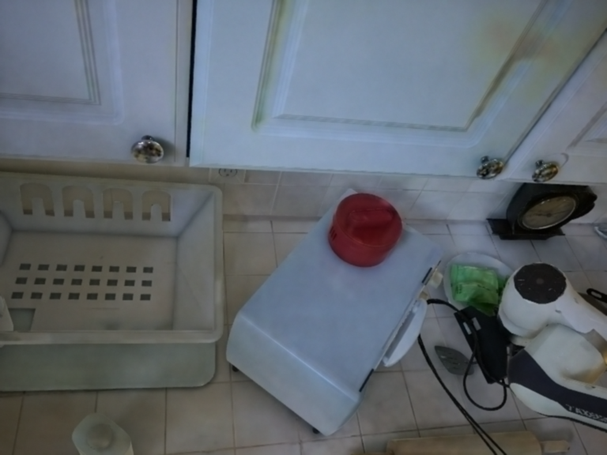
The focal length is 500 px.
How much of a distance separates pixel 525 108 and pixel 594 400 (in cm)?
36.9

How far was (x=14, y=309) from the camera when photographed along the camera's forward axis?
88.5 cm

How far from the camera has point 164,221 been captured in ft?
3.30

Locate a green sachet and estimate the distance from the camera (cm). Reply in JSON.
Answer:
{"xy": [471, 287], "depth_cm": 107.9}

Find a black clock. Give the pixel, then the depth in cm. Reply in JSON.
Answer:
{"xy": [543, 202], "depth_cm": 114.6}

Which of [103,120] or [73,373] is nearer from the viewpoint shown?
[103,120]

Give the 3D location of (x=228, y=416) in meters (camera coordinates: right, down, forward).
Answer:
(-0.130, 0.325, 0.857)

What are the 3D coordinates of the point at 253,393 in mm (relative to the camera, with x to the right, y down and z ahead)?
(-90, 297, 890)

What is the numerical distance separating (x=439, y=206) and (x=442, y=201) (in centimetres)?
2.1

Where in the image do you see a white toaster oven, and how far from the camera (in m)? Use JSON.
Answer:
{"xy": [290, 334], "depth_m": 0.752}

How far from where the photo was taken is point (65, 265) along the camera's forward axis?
94.2cm

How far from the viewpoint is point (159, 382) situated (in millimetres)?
859

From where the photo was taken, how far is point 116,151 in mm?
502

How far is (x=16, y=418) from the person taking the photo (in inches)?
30.99

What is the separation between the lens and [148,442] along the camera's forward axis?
80.6cm

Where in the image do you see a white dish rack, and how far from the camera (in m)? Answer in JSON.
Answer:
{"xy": [96, 243], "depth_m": 0.980}

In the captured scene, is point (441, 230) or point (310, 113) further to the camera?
point (441, 230)

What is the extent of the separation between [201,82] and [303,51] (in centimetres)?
9.7

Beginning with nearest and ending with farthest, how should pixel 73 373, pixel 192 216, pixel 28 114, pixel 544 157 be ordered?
pixel 28 114
pixel 544 157
pixel 73 373
pixel 192 216

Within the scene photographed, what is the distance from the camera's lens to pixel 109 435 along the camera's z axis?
66.8 centimetres

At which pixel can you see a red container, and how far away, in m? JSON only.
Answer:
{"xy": [352, 226], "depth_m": 0.830}

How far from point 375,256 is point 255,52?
0.47 m
